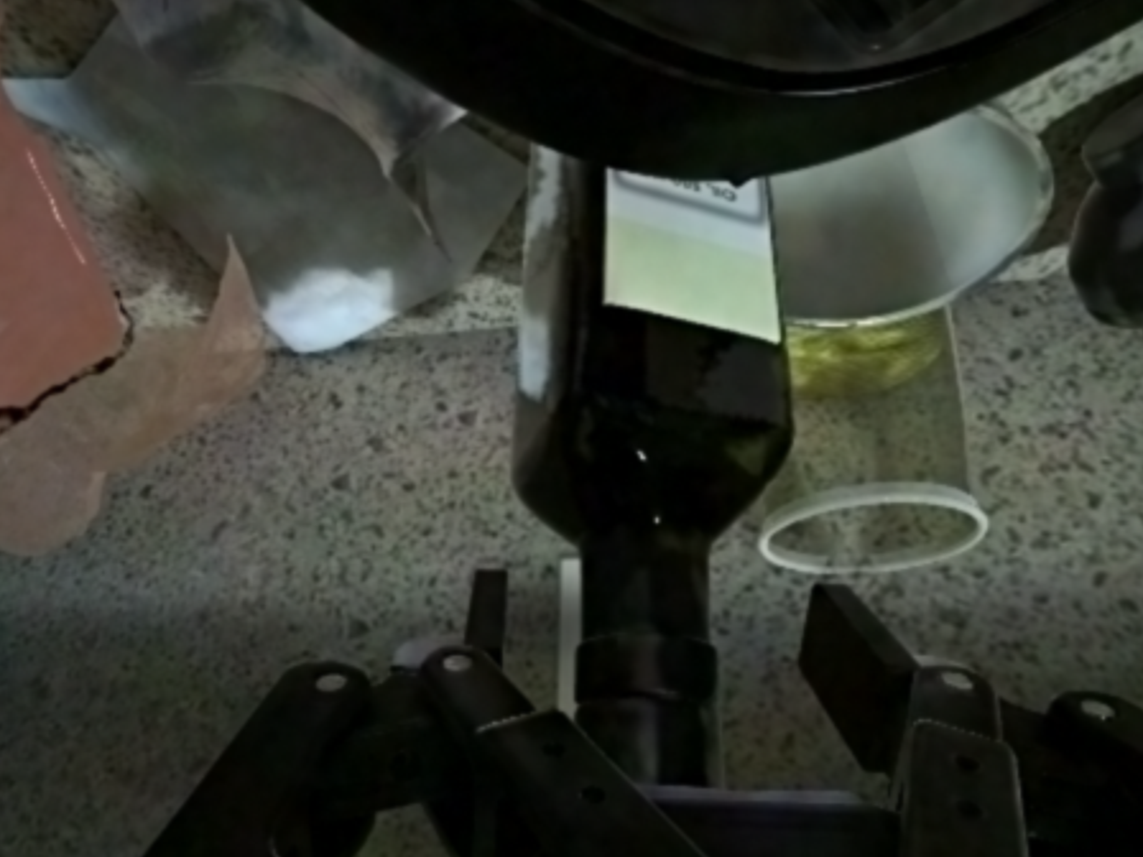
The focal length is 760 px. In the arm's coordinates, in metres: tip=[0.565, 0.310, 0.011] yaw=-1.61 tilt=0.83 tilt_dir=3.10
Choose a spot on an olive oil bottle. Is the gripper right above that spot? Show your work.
Olive oil bottle: pixel (634, 340)
Spot straight below the gripper: (650, 555)
Gap right in the picture ~ -0.009 m
Gap up in the picture ~ 0.035 m
Picture right, in the arm's axes = (cos(yaw), sin(yaw)) = (cos(-1.61), sin(-1.61)) = (-0.039, -0.999)
Picture up, in the arm's axes = (-sin(yaw), cos(yaw)) = (0.999, -0.039)
Move = gap right * picture right + gap up * picture up = -0.009 * (-0.039, -0.999) + 0.035 * (0.999, -0.039) = (0.035, 0.008) m
New position = tip + move = (0.565, 0.310) + (0.035, 0.008) = (0.600, 0.318) m
Length of the move = sqrt(0.035**2 + 0.008**2) = 0.036 m
Lined up (within 0.02 m)? 0.036 >= 0.02, so no
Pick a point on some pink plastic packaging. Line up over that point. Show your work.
Pink plastic packaging: pixel (3, 368)
Spot straight below the gripper: (650, 555)
Gap right in the picture ~ -0.246 m
Gap up in the picture ~ -0.113 m, after correcting for the viewing angle (in raw pixels, the point is above the landing spot)
Picture right, in the arm's axes = (cos(yaw), sin(yaw)) = (cos(-1.61), sin(-1.61)) = (-0.039, -0.999)
Picture up, in the arm's axes = (-sin(yaw), cos(yaw)) = (0.999, -0.039)
Move = gap right * picture right + gap up * picture up = -0.246 * (-0.039, -0.999) + (-0.113) * (0.999, -0.039) = (-0.103, 0.250) m
New position = tip + move = (0.565, 0.310) + (-0.103, 0.250) = (0.462, 0.560) m
Length of the move = sqrt((-0.103)**2 + 0.250**2) = 0.270 m
Already lined up (within 0.02 m)? 0.270 >= 0.02, so no
